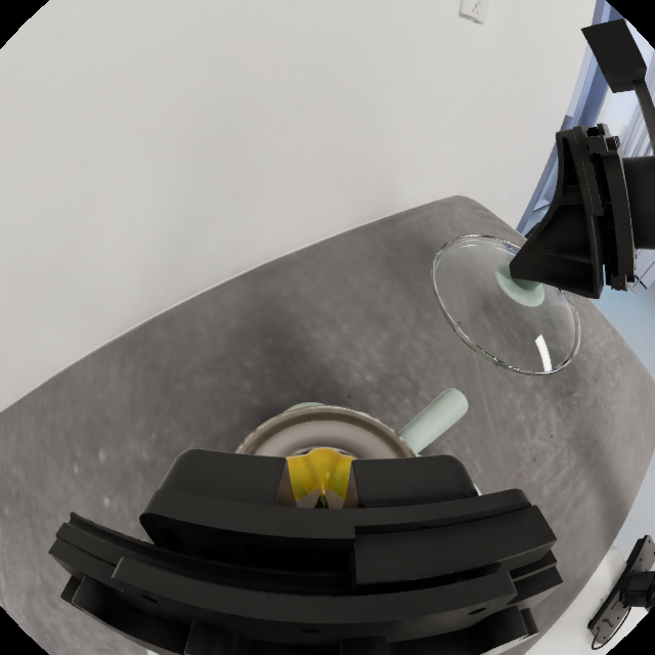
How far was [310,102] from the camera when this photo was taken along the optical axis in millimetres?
334

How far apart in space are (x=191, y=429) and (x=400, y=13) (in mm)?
682

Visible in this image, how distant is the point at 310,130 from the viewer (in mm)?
371

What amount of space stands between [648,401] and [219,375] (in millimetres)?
848

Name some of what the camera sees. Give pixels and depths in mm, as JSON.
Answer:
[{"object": "lid", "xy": [500, 308], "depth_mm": 198}]

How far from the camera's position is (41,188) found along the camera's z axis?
20.3 centimetres

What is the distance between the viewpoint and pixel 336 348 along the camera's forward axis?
0.426 m

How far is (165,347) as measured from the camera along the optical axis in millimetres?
421

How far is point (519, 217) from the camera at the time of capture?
110.3 centimetres

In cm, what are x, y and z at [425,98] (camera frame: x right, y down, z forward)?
(18.1, -42.3, 41.2)

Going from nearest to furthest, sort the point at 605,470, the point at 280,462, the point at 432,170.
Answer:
the point at 280,462
the point at 605,470
the point at 432,170

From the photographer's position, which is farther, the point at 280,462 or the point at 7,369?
the point at 7,369

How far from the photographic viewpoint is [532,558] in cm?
2.6

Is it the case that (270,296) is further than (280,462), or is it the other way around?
(270,296)

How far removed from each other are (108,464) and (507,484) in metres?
0.554

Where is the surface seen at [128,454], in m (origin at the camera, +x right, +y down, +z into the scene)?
(-0.279, 0.178, 0.323)

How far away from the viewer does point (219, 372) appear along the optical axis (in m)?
0.401

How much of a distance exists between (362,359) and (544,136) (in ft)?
3.569
